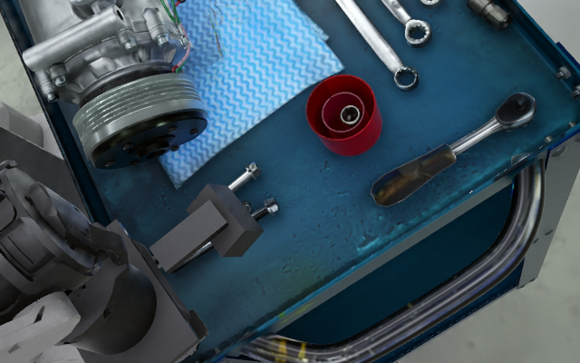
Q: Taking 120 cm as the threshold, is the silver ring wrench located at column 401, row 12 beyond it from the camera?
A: no
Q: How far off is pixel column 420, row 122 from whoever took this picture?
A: roughly 53 cm
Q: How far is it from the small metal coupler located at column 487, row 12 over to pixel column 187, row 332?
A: roughly 35 cm
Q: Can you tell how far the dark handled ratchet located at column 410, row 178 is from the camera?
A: roughly 50 cm
